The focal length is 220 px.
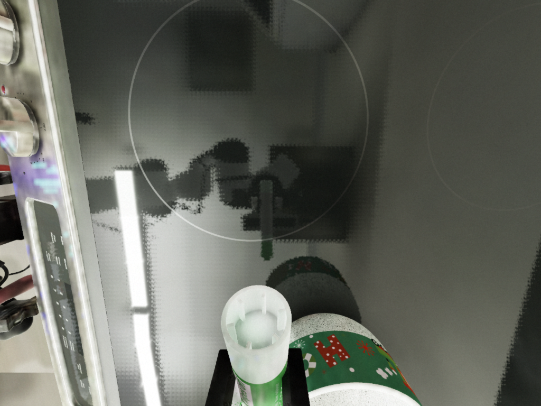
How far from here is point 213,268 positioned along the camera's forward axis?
218mm

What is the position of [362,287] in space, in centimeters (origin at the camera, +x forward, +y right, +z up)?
(22.4, 9.3, -8.6)

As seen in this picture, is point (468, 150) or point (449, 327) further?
point (449, 327)

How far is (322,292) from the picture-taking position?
0.736ft

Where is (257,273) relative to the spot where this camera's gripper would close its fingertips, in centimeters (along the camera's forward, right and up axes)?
(13.9, -1.0, -0.8)

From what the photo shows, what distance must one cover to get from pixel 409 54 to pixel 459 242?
0.178m

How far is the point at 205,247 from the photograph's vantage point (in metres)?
0.213

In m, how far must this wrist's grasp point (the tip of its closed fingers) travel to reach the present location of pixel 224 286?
0.150

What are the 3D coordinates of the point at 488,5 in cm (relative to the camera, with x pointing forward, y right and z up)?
(17.3, 17.2, 15.5)

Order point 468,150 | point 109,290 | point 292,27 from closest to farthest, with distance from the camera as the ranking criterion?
point 292,27
point 468,150
point 109,290

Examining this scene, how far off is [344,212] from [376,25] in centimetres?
15.4

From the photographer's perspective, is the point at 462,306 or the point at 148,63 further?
the point at 462,306

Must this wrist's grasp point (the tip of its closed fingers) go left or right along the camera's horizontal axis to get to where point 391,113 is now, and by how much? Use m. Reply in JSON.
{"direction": "right", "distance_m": 0.107}

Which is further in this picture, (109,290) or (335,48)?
(109,290)

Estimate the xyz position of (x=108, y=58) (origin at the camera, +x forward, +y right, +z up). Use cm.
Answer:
(17.8, -13.1, 11.6)

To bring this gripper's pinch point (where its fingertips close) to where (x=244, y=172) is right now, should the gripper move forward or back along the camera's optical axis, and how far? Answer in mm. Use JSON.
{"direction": "forward", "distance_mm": 118}

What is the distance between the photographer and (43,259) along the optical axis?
0.861 feet

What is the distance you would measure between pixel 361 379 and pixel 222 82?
0.237 metres

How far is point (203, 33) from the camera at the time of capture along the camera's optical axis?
175mm

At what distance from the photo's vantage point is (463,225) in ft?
0.693

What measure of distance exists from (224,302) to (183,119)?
0.179 metres

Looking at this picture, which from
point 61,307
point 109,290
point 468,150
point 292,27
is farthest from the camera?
point 61,307

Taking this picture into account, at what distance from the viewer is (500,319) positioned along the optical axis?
0.766ft

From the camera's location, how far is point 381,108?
0.617 ft

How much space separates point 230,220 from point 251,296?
0.146 metres

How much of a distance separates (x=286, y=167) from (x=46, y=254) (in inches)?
11.68

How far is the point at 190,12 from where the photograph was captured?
172 millimetres
